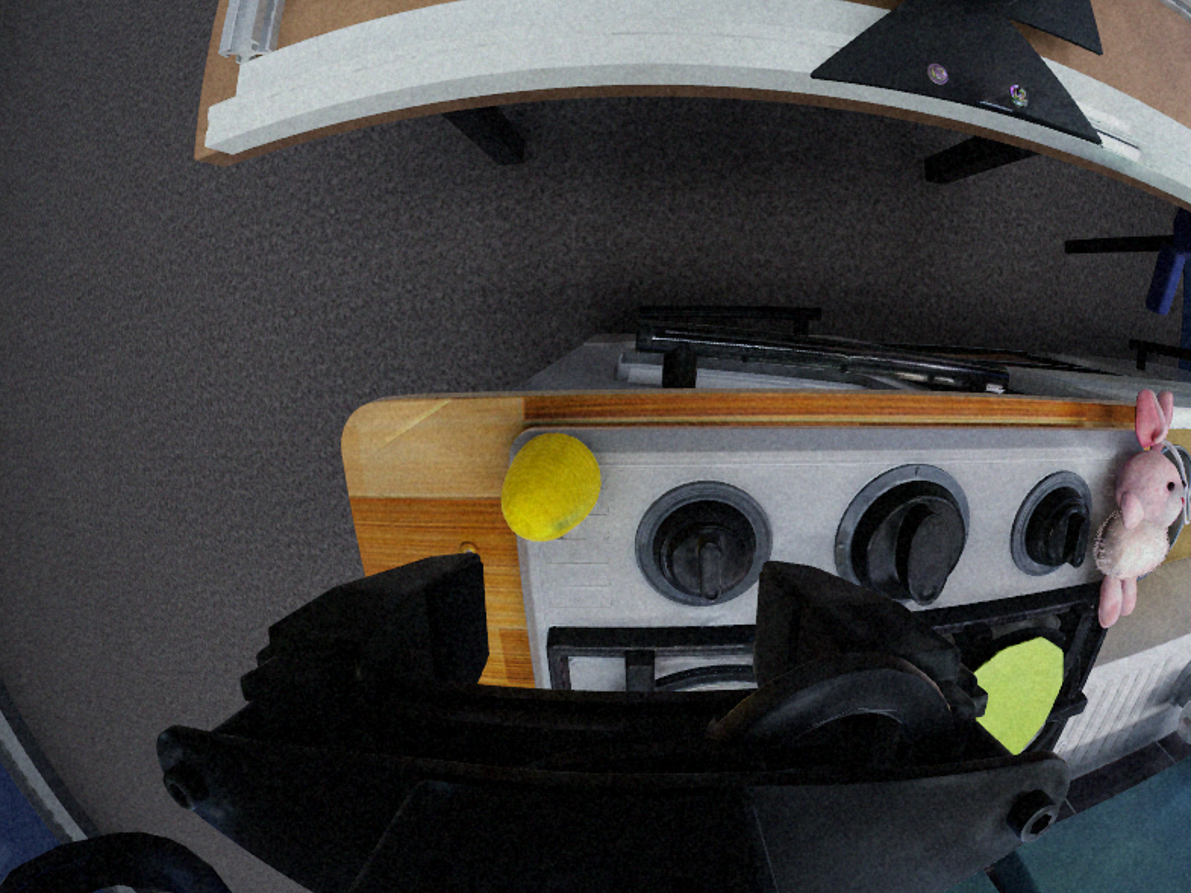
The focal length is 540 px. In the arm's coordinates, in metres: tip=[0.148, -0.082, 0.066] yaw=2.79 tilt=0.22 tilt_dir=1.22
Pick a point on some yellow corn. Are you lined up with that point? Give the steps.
Yellow corn: at (543, 495)
Spot straight below the gripper: (628, 484)
Error right in the image: about -0.022 m
Error up in the image: about 0.009 m (measured in the arm's xy plane; from this camera angle, the point appears below the landing spot)
Image right, in the arm's axes = (cos(yaw), sin(yaw)) = (cos(2.79), sin(2.79)) = (-0.939, 0.344)
Image up, in the arm's axes = (-sin(yaw), cos(yaw)) = (-0.344, -0.939)
Move = error right * image right + error up * image up = -0.022 * (-0.939, 0.344) + 0.009 * (-0.344, -0.939) = (0.018, -0.016) m
New position = tip + move = (0.148, -0.082) + (0.018, -0.016) = (0.166, -0.098) m
Length of the move = sqrt(0.018^2 + (-0.016)^2) = 0.024 m
Lined up (within 0.02 m)? 0.024 >= 0.02, so no
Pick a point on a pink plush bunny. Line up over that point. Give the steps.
Pink plush bunny: at (1129, 535)
Spot straight below the gripper: (628, 484)
Error right in the image: about 0.215 m
Error up in the image: about -0.019 m
Image right, in the arm's axes = (cos(yaw), sin(yaw)) = (cos(2.79), sin(2.79)) = (-0.939, 0.344)
Image up, in the arm's axes = (-sin(yaw), cos(yaw)) = (-0.344, -0.939)
Move = error right * image right + error up * image up = 0.215 * (-0.939, 0.344) + (-0.019) * (-0.344, -0.939) = (-0.195, 0.092) m
New position = tip + move = (0.148, -0.082) + (-0.195, 0.092) = (-0.047, 0.010) m
Length of the move = sqrt((-0.195)^2 + 0.092^2) = 0.216 m
Lined up already (within 0.02 m)? 0.216 >= 0.02, so no
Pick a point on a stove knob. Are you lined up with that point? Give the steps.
Stove knob: at (887, 557)
Spot straight below the gripper: (628, 484)
Error right in the image: about 0.093 m
Error up in the image: about -0.024 m
Image right, in the arm's axes = (cos(yaw), sin(yaw)) = (cos(2.79), sin(2.79)) = (-0.939, 0.344)
Image up, in the arm's axes = (-sin(yaw), cos(yaw)) = (-0.344, -0.939)
Move = error right * image right + error up * image up = 0.093 * (-0.939, 0.344) + (-0.024) * (-0.344, -0.939) = (-0.079, 0.055) m
New position = tip + move = (0.148, -0.082) + (-0.079, 0.055) = (0.069, -0.027) m
Length of the move = sqrt((-0.079)^2 + 0.055^2) = 0.096 m
Lined up (within 0.02 m)? 0.096 >= 0.02, so no
